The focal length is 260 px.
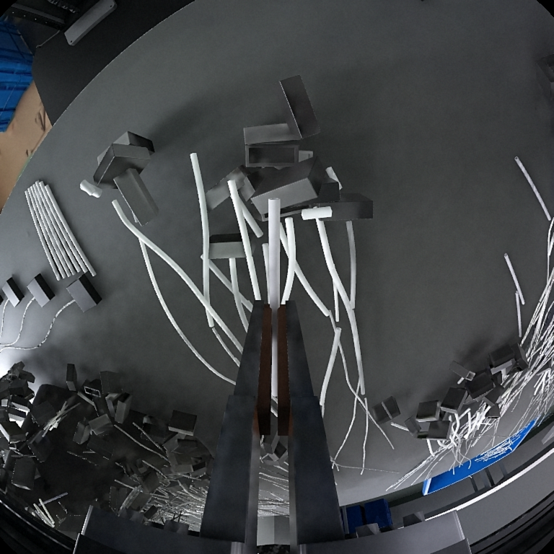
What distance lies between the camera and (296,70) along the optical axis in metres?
0.125

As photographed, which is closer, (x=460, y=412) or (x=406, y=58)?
(x=406, y=58)

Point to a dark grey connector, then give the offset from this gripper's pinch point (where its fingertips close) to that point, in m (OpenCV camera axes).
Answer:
(91, 299), offset (-0.165, 0.004, 0.091)

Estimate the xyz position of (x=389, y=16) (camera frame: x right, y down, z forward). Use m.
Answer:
(0.075, -0.174, 0.100)

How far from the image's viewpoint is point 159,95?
0.426 feet

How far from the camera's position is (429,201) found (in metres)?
0.164

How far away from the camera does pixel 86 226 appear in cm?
17.1

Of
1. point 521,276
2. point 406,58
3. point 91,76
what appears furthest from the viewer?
point 91,76

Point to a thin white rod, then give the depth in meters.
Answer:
(45, 222), 0.163 meters

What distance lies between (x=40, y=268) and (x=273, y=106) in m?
0.262

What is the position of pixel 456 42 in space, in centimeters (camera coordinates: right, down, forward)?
(13.1, -17.1, 10.2)

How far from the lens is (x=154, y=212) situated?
0.392ft

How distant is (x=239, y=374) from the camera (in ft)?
0.216

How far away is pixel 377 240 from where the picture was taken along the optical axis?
179 millimetres

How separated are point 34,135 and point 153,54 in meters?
1.272

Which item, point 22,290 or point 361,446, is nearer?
point 22,290

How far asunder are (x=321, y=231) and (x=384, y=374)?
0.620 ft

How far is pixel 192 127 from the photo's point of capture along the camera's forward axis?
0.142 meters

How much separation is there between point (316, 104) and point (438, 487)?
1472 mm
